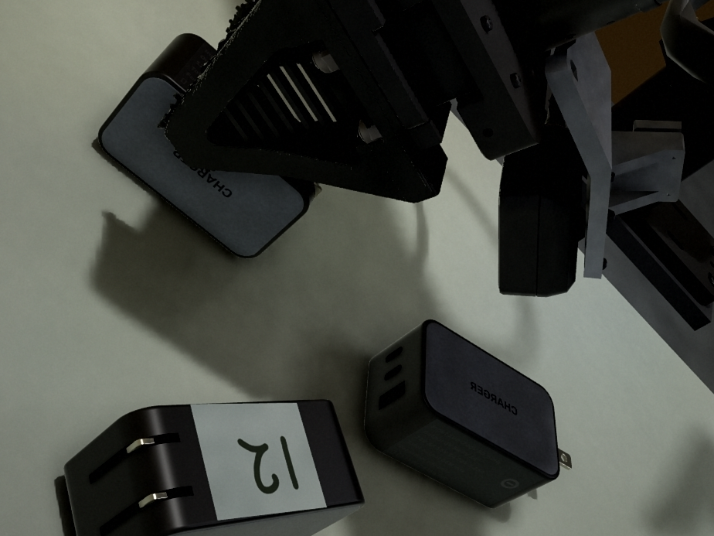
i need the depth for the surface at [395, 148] 22.2 cm.
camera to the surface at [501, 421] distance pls 31.0 cm.
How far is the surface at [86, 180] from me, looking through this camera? 28.7 cm.
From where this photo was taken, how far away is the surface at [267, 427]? 22.7 cm.
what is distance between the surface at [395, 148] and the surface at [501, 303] 20.1 cm.
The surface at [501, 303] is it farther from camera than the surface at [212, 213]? Yes.
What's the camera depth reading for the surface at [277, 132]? 24.6 cm.
